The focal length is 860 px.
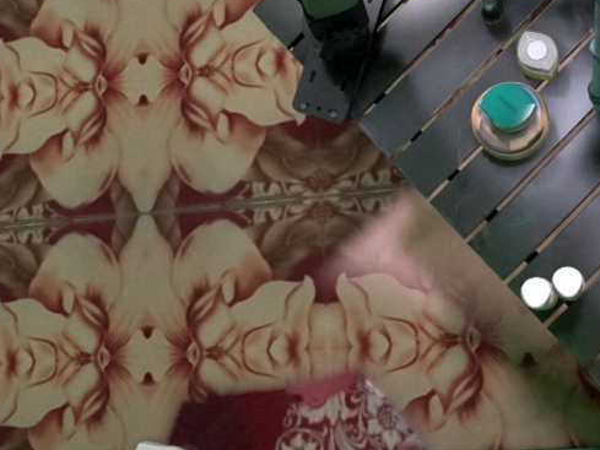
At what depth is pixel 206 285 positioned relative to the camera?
1.599 meters

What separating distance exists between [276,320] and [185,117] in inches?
16.68

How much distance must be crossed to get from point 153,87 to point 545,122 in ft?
3.120

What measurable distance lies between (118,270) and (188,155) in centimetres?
25.1

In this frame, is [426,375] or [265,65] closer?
[426,375]

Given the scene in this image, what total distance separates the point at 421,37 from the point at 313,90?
14.3 centimetres

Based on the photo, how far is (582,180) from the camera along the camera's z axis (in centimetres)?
92.6

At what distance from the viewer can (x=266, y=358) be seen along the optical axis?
154.8 centimetres

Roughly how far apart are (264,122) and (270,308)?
0.341m

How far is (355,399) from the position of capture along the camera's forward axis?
58.66 inches

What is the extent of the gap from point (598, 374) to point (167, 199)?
0.954 meters

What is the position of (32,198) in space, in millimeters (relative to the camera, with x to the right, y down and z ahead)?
(-513, -55, 1732)

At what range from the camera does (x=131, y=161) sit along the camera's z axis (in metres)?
1.673

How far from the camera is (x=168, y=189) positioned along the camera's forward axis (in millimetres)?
1642

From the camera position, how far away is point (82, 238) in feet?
5.540

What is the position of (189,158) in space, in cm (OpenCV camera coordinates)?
(-20.4, -12.5, 163.5)

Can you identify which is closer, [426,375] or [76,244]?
[426,375]

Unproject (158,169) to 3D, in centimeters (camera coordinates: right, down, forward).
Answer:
(-26.3, -10.6, 165.3)

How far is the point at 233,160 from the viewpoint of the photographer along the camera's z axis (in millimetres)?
1606

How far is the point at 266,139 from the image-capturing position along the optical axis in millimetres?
1589
